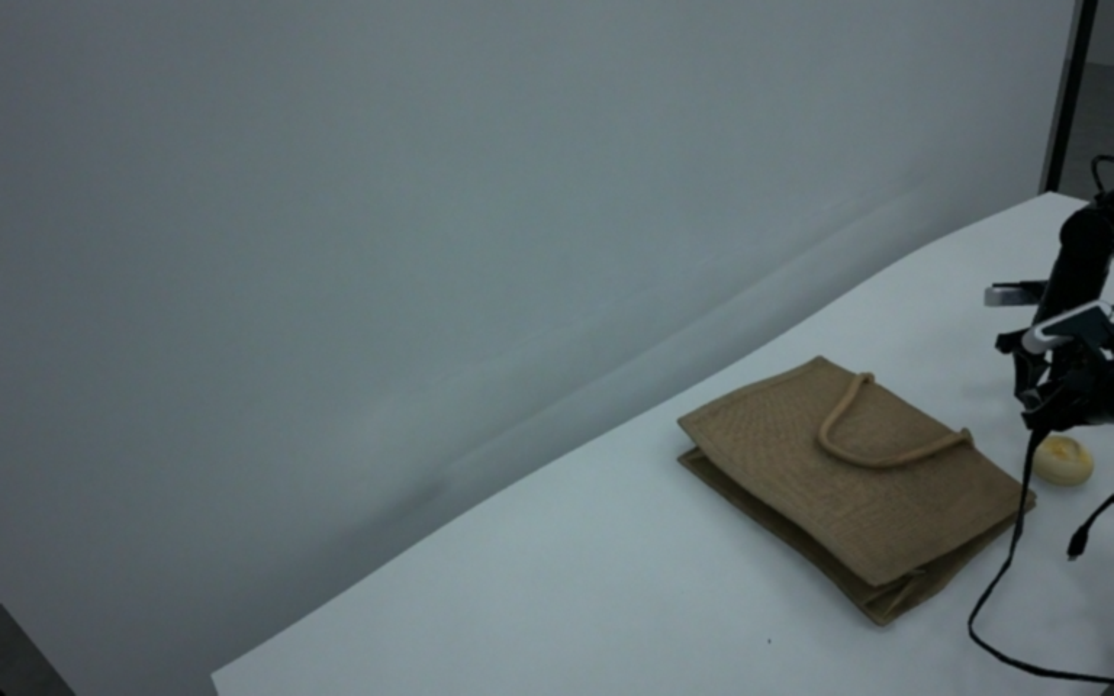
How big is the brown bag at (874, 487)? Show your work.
Physical size ≈ 35.9 cm
Endpoints: (748, 384), (966, 563)
Size in pixels = sqrt((966 - 748)^2 + (563 - 384)^2) = 282 px
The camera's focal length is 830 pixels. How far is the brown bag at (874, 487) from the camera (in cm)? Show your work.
Depth = focal length * physical size / size in pixels = 830 * 35.9 / 282 = 105.7 cm
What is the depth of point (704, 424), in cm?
114.0
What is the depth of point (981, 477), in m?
1.004
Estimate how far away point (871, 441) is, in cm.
106.7
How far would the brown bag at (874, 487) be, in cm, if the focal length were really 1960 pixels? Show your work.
Depth = focal length * physical size / size in pixels = 1960 * 35.9 / 282 = 249.5 cm
